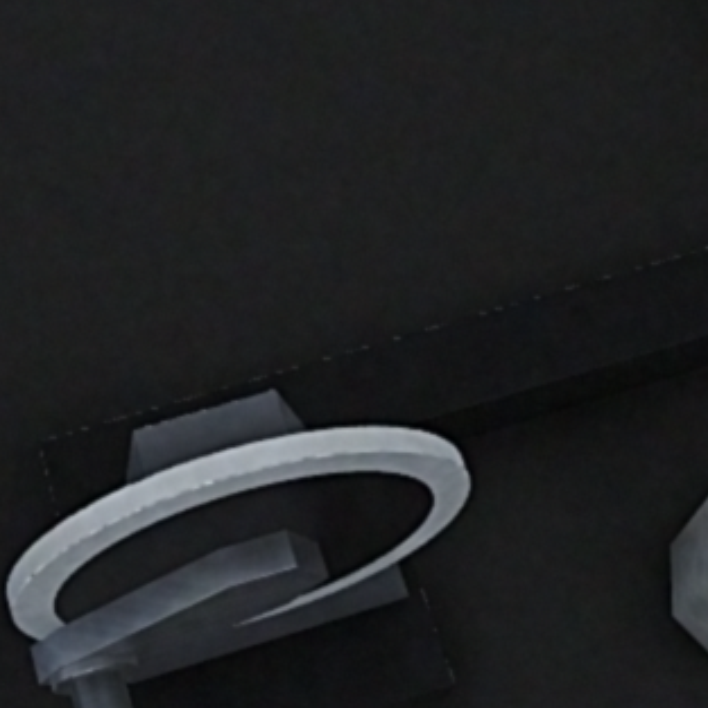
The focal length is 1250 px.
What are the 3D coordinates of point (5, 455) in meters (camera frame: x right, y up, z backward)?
(-0.094, -0.028, -0.335)

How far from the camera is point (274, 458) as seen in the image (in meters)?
0.185

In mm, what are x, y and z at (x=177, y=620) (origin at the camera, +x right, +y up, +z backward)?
(-31, -47, -215)

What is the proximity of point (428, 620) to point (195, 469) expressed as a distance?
0.132 meters

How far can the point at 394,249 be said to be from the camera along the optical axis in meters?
0.363

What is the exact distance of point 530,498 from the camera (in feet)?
1.081

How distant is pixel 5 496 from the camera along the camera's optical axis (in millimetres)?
330

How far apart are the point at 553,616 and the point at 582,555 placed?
0.061 feet

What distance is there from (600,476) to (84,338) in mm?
147

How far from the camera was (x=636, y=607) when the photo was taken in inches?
12.46

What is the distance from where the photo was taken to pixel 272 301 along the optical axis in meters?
0.356

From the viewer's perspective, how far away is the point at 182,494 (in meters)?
0.183

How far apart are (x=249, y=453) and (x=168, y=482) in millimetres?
13

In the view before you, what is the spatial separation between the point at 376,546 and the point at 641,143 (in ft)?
0.626

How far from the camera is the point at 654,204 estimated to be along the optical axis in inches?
14.56

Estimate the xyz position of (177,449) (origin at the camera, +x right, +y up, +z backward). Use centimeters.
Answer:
(-3.1, -1.7, -21.6)

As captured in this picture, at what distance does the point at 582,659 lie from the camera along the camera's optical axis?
31.0 centimetres
